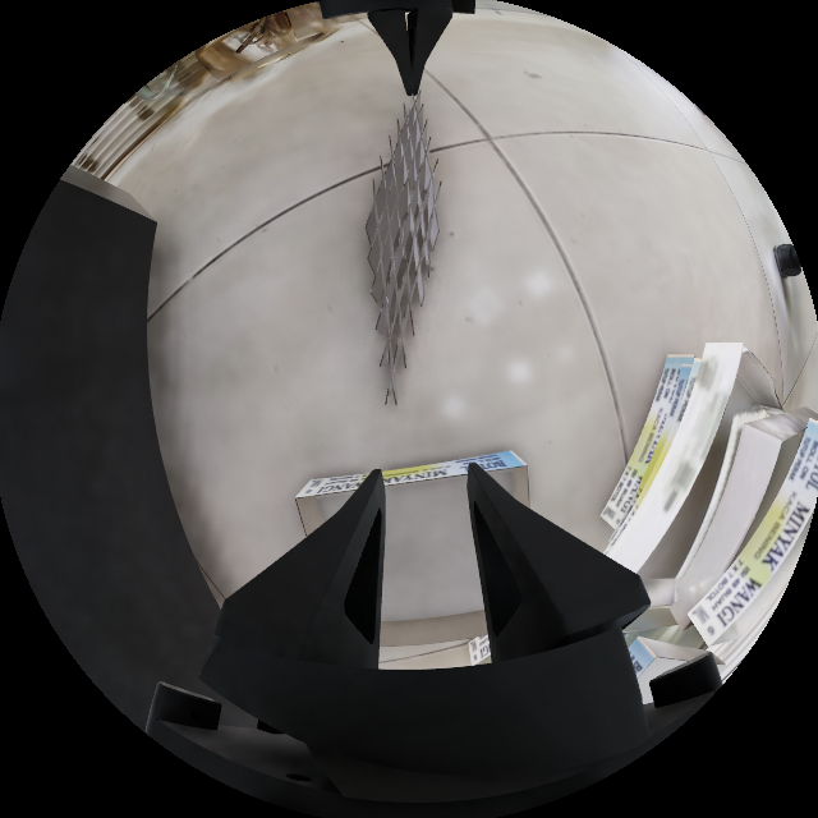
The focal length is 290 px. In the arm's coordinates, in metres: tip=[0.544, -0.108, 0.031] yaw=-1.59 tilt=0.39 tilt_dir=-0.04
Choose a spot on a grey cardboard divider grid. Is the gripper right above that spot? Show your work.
Grey cardboard divider grid: pixel (416, 142)
Going straight down, the gripper lands at: (421, 434)
Error right in the picture ≈ 0.011 m
Error up in the picture ≈ 0.208 m
Picture right, in the arm's axes = (cos(yaw), sin(yaw)) = (cos(-1.59), sin(-1.59)) = (-0.019, -1.000)
Picture up, in the arm's axes = (-sin(yaw), cos(yaw)) = (1.000, -0.019)
Move = error right × picture right + error up × picture up = 0.011 × (-0.019, -1.000) + 0.208 × (1.000, -0.019) = (0.208, -0.015) m
Goal = tip + move = (0.544, -0.108) + (0.208, -0.015) = (0.752, -0.123) m
Length of the move = √(0.208² + (-0.015)²) = 0.209 m
Lined up (within 0.02 m)? 0.209 ≥ 0.02, so no
